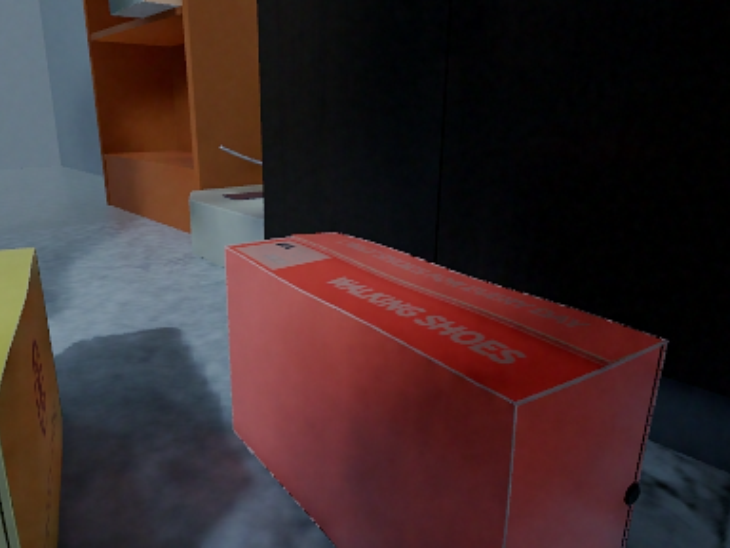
- camera-to-pixel (481, 545) distance: 240 mm
- pixel (495, 56) depth (from camera): 503 mm
- measured depth of pixel (518, 214): 515 mm
- pixel (295, 274) distance from viewpoint: 369 mm
- distance from camera to pixel (462, 29): 521 mm
- pixel (481, 545) → pixel (462, 29) length: 448 mm
- camera range to pixel (546, 284): 508 mm
